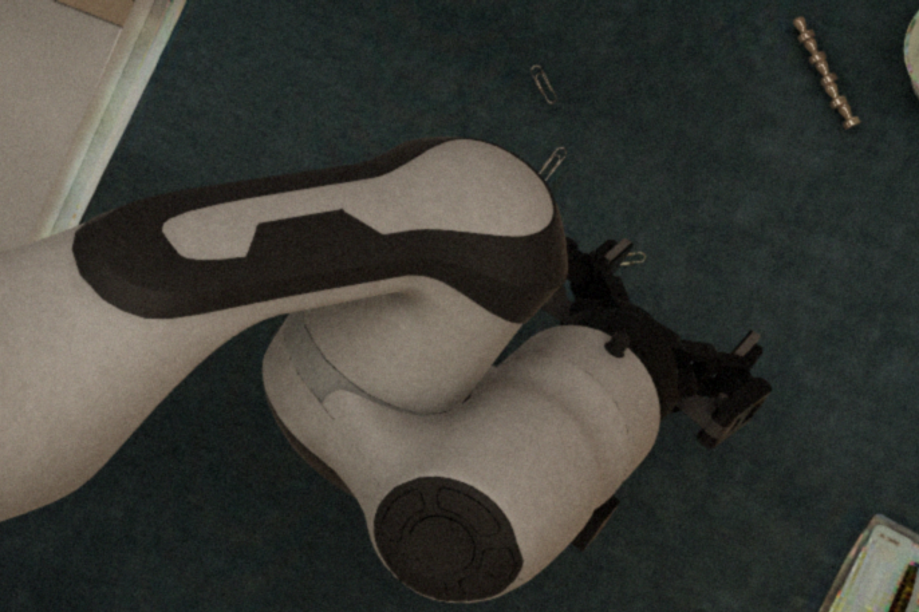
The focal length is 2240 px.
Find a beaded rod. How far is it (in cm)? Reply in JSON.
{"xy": [823, 63], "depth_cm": 149.6}
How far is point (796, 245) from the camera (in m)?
1.497
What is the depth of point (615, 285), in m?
1.260
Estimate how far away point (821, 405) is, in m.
1.487
